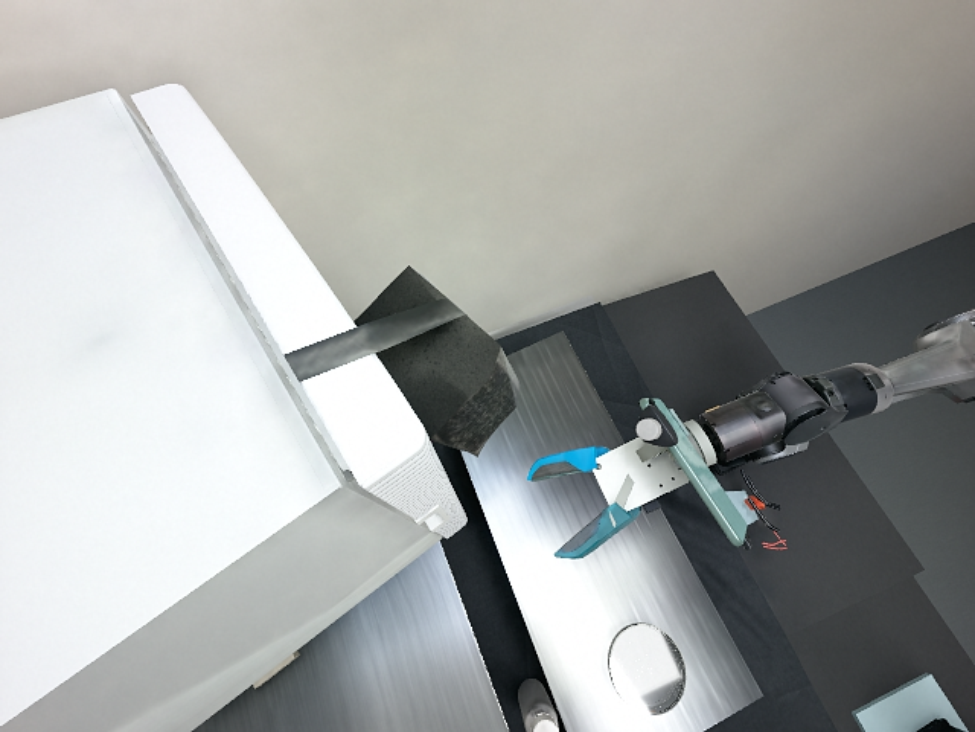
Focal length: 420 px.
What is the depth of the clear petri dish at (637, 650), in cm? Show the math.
Actual size ≈ 10.2 cm
Opposite edges: (608, 668), (685, 668)
Apparent size = 685 − 608 = 77 px
Depth = focal length × actual size / apparent size = 420 × 10.2 / 77 = 55.6 cm
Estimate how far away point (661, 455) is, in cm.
47.9
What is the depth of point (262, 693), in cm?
54.5
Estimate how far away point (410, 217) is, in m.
0.56
